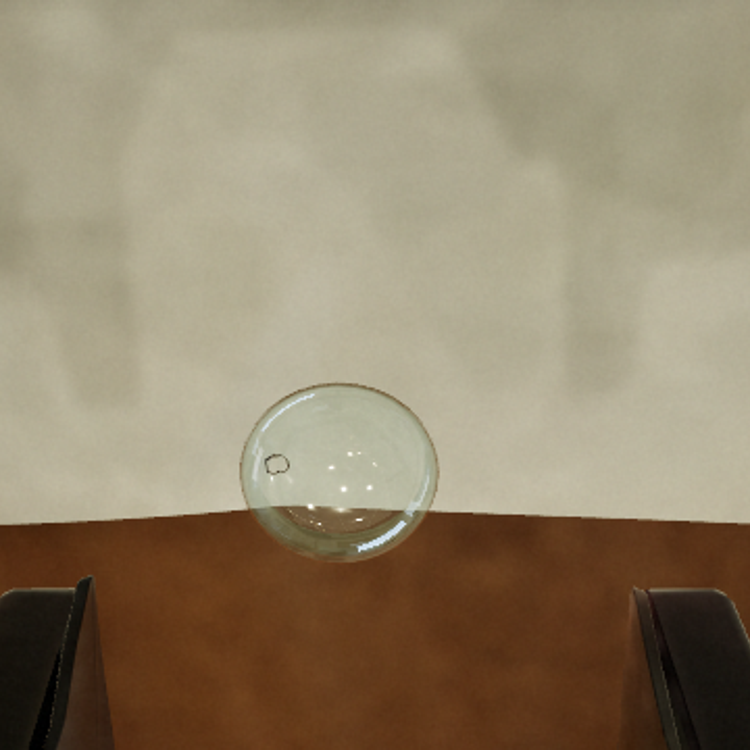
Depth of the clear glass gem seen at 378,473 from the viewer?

Estimated at 14 centimetres.

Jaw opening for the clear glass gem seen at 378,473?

roughly 2 centimetres

